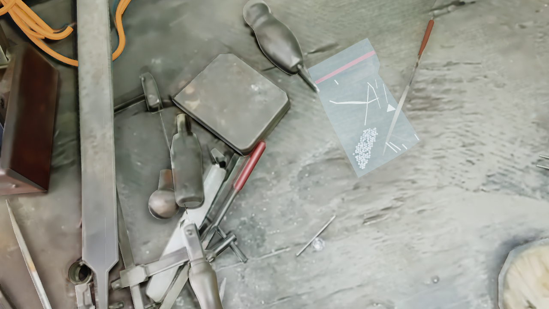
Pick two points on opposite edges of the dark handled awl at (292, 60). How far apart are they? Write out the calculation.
True size ≈ 10.2 cm
Opposite edges: (245, 3), (319, 92)
Size in the image = √((319 - 245)² + (92 - 3)²) = 116 px
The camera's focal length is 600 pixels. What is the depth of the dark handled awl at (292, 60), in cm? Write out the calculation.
Depth = focal length · true size / size in the image = 600 · 10.2 / 116 = 52.8 cm
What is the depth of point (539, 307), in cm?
41.6
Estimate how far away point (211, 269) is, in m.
0.46
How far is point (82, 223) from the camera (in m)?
0.48
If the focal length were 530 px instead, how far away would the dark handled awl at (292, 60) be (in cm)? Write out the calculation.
Depth = focal length · true size / size in the image = 530 · 10.2 / 116 = 46.6 cm
